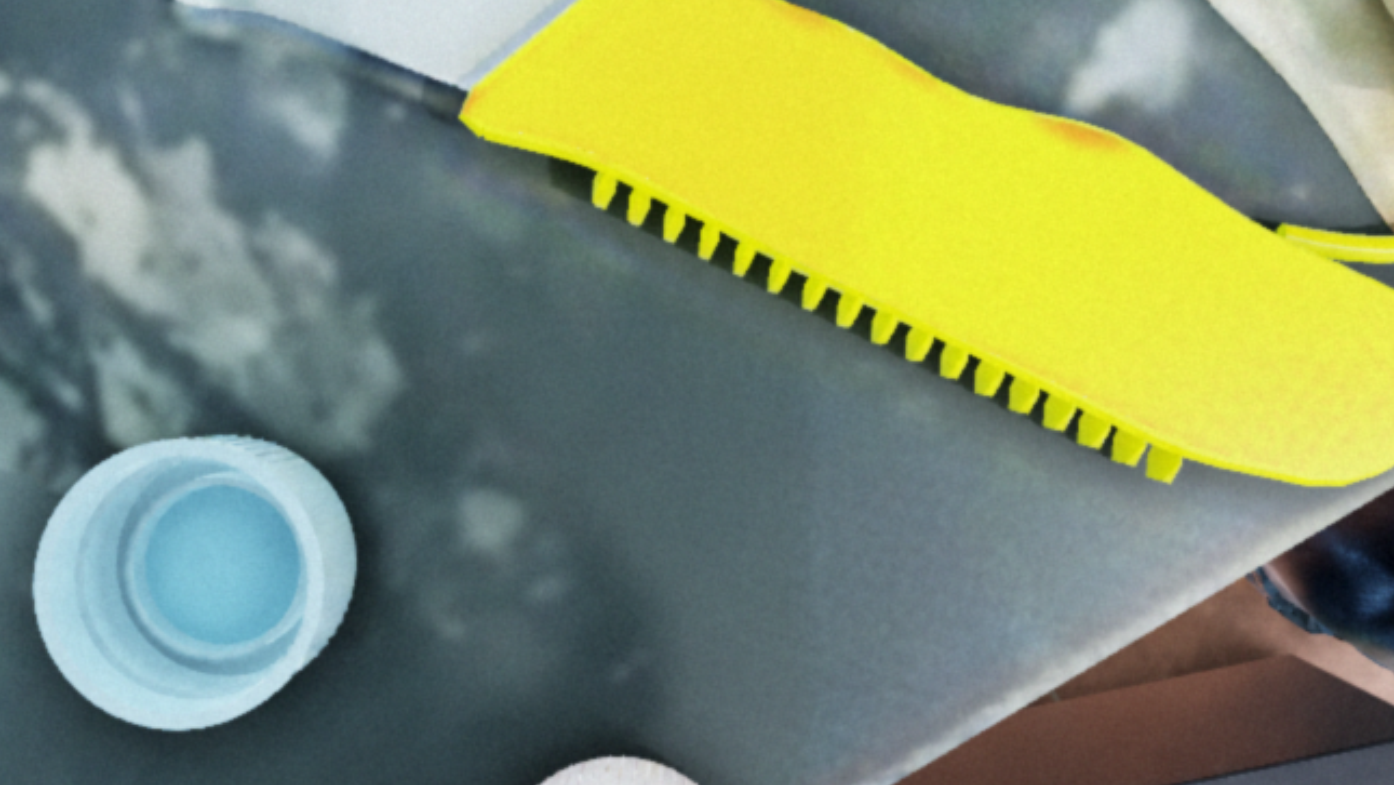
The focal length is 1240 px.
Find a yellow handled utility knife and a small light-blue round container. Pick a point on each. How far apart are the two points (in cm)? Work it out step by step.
Yellow handled utility knife: pixel (932, 230), depth ~ 14.1 cm
Small light-blue round container: pixel (236, 574), depth ~ 14.8 cm
Gap across the image ~ 9.1 cm
Depth gap = 14.8 - 14.1 = 0.7 cm
Distance = sqrt(gap across the image**2 + depth gap**2) = sqrt(9.1**2 + 0.7**2) = 9.1 cm
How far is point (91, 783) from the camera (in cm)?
15.1
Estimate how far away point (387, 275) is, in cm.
15.3
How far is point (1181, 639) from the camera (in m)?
1.061
